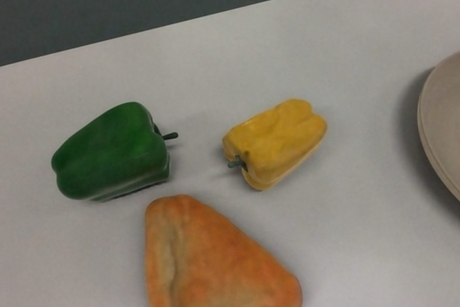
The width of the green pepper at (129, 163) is 89 mm.
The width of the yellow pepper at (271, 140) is 58 mm.
